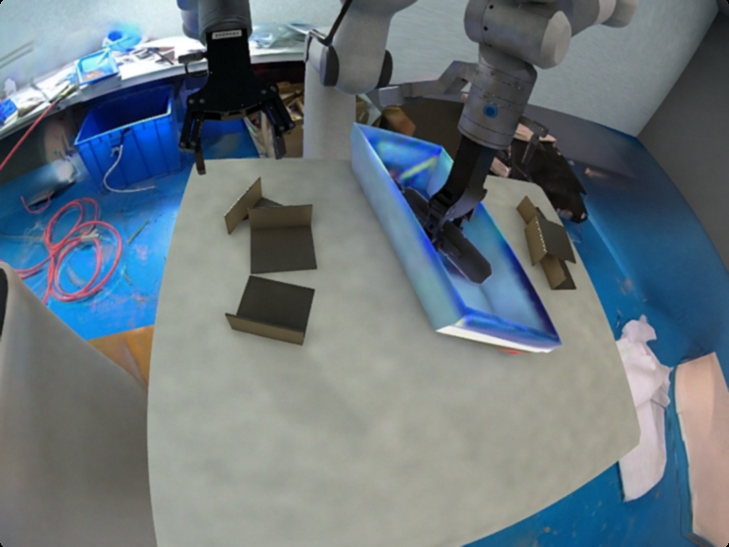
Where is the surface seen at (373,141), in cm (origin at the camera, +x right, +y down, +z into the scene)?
(1.3, -19.6, 43.7)

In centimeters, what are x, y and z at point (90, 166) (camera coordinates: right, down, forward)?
(-140.8, -54.9, 110.3)

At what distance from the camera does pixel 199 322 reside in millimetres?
308

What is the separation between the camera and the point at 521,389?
1.112 feet

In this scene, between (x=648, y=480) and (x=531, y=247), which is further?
(x=648, y=480)

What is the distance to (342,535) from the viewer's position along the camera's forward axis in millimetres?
224

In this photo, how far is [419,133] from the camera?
153.6 centimetres

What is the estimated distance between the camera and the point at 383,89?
331 millimetres

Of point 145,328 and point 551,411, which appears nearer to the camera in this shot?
point 551,411

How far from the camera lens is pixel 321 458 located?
0.26m

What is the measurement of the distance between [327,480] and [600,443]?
382mm

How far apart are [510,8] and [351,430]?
412 mm

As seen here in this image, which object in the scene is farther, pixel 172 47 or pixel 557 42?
pixel 172 47

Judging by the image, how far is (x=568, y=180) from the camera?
5.309 ft

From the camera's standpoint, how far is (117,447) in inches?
15.30

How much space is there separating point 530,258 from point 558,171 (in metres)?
1.55

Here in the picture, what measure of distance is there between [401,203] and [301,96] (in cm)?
153.4
